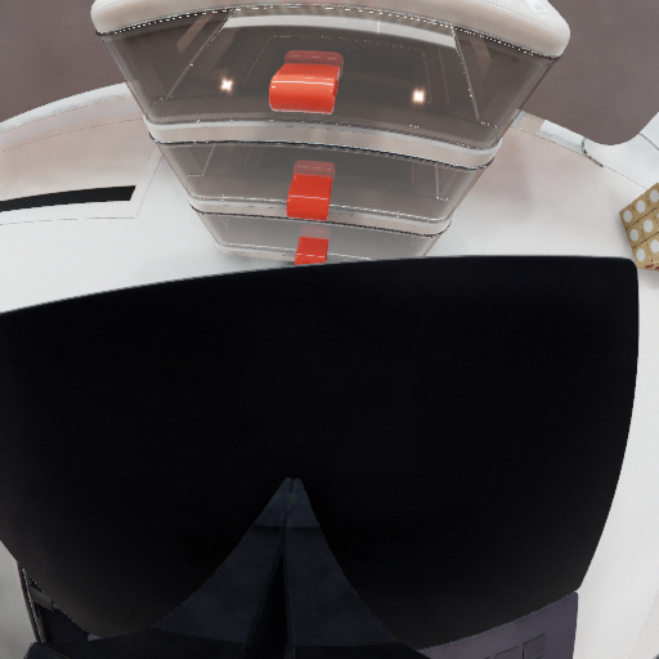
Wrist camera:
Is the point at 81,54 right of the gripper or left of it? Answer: Left for the point at 81,54.
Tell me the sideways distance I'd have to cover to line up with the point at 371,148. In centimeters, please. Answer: Roughly 2.5 cm right for the point at 371,148.
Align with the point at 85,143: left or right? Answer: I'm going with left.
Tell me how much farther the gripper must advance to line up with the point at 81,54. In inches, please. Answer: 6.8 in from the fingertips.
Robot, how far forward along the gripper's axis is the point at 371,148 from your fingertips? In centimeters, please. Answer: Approximately 3.9 cm.
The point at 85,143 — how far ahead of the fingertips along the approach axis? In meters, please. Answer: Roughly 0.196 m ahead of the tips.
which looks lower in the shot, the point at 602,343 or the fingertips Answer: The fingertips are lower in the shot.
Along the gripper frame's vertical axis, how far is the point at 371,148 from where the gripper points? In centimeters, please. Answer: Shift 10.2 cm up.
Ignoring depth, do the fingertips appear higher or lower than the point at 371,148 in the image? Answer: The fingertips are lower in the image.
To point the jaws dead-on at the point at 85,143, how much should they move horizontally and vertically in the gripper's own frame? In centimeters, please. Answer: The gripper should go 21.4 cm left and 17.0 cm up.
